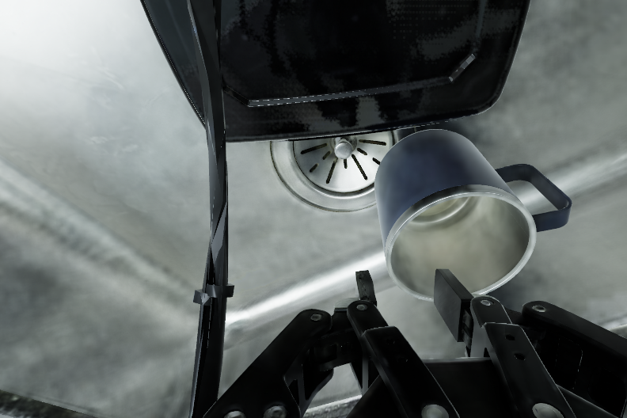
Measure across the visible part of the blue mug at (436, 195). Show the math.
Actual span ~ 12.5 cm
Edges: (389, 149), (516, 274)
Span in the image = sqrt((516 - 389)**2 + (274 - 149)**2) = 178 px
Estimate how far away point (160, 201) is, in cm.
27.0
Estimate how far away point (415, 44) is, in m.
0.16
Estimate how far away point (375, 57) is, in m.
0.16
